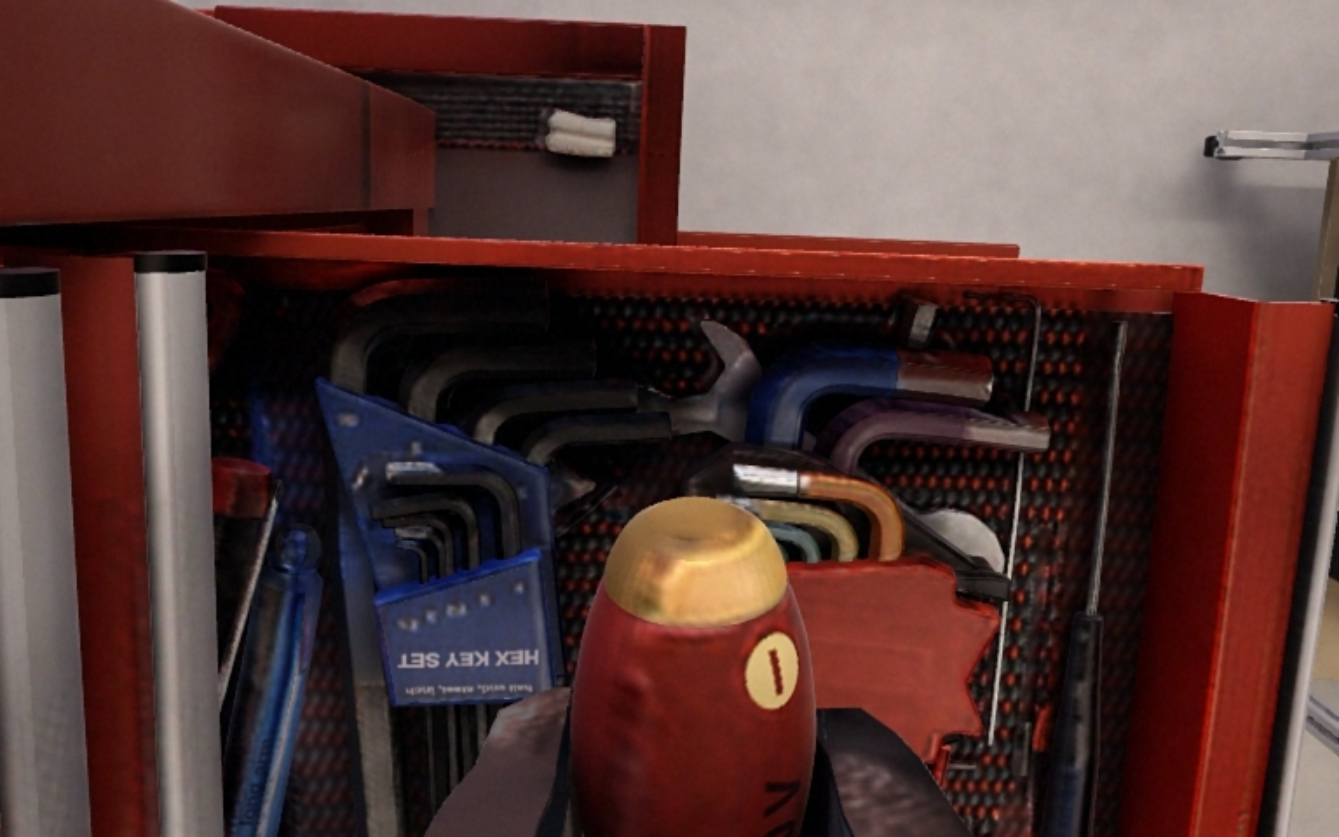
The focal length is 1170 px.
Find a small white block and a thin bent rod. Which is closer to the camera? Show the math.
Small white block: at (600, 140), depth ≈ 33.8 cm
Thin bent rod: at (975, 293), depth ≈ 23.4 cm
Depths: 23.4 < 33.8
Answer: thin bent rod
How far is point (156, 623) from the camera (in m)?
0.150
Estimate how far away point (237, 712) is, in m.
0.236
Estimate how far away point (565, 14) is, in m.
0.989
